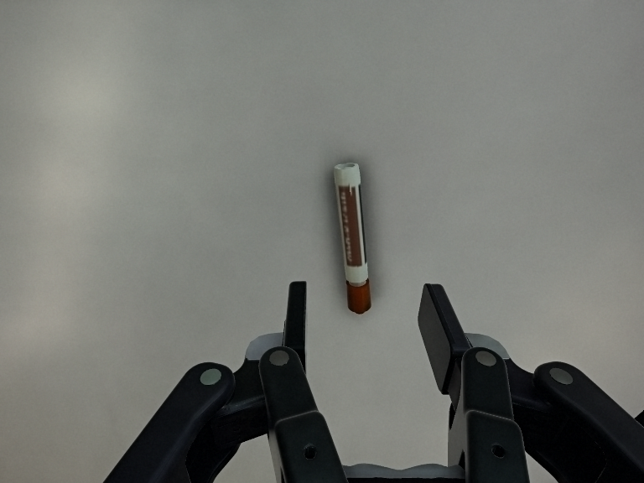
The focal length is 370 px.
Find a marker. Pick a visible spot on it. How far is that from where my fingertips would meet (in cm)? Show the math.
Where the fingertips would meet: at (363, 298), depth ~ 15.3 cm
Marker: at (359, 276), depth ~ 27.8 cm
Ahead = object depth - fingertip depth = 27.8 - 15.3 = 12.5 cm
Right of the fingertips ~ 1.1 cm
Down from the fingertips ~ 0.3 cm
Total distance = sqrt(ahead**2 + right**2 + down**2) = sqrt(12.5**2 + 1.1**2 + 0.3**2) = 12.6 cm
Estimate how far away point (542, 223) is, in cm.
27.6
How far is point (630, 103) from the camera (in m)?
0.240
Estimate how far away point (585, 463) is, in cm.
10.0
